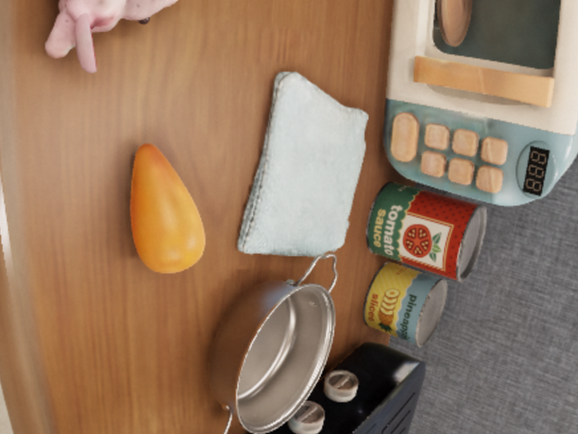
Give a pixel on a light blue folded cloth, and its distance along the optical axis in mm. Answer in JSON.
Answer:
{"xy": [305, 142], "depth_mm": 323}

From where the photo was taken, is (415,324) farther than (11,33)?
Yes

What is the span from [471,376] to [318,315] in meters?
0.252

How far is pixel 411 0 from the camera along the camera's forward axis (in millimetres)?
372

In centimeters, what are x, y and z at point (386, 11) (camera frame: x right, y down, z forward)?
(7.3, -15.4, 38.2)

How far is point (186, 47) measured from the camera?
0.786 feet

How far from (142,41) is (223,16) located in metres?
0.051

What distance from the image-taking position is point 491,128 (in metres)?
0.362

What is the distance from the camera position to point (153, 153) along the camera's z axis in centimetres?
22.3

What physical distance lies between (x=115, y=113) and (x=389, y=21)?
0.818 ft

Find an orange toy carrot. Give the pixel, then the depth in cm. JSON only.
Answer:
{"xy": [182, 230], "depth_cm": 22.5}

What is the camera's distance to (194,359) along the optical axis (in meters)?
0.302

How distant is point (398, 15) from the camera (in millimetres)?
382

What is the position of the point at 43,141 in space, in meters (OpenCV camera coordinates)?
(-0.094, -0.030, 0.192)

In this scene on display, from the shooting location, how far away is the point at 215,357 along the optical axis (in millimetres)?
304

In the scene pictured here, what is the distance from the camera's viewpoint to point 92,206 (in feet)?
0.721

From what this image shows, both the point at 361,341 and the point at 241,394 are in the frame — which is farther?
the point at 361,341

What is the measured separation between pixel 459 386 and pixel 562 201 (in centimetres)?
22.6

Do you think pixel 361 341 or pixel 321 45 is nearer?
pixel 321 45

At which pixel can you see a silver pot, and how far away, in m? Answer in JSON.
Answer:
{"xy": [271, 353], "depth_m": 0.369}

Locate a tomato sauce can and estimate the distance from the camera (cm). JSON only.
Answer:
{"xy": [394, 230], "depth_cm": 42.7}
